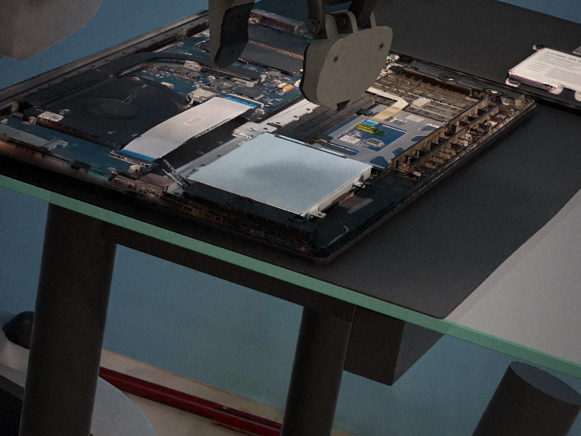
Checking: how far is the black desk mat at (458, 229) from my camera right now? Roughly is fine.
4 ft
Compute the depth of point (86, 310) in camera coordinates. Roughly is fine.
4 ft
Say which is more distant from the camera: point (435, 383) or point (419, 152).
point (435, 383)
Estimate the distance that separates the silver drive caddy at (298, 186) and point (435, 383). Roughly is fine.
4 ft
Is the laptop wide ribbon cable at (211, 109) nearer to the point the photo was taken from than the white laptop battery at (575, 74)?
yep
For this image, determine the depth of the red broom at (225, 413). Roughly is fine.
8 ft
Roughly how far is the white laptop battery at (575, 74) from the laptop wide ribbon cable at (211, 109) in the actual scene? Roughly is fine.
1 ft
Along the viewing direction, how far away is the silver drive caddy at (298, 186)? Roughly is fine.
4 ft
